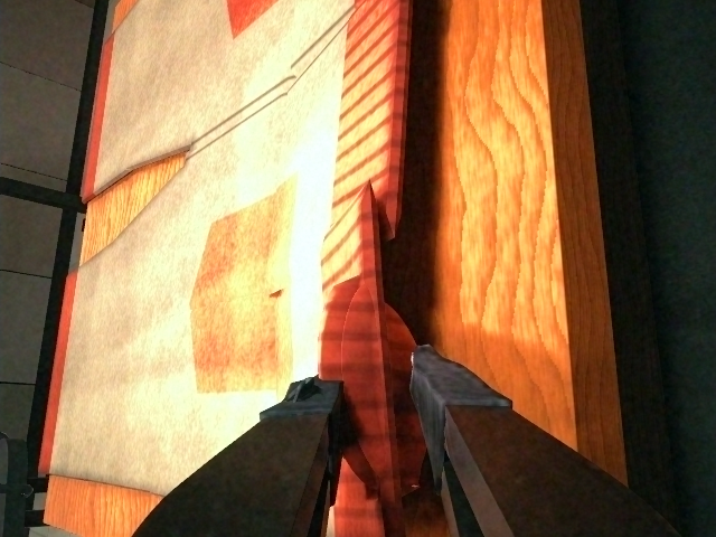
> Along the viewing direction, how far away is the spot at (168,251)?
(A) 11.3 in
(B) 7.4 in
(A) 11.3 in
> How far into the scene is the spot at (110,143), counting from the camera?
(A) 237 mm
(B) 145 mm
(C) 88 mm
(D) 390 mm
(D) 390 mm
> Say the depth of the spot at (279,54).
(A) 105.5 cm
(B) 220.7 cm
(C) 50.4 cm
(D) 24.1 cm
(D) 24.1 cm
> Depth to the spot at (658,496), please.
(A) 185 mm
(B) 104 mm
(A) 185 mm
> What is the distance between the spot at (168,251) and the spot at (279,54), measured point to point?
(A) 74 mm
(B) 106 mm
(B) 106 mm
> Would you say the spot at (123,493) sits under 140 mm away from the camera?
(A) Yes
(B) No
(B) No
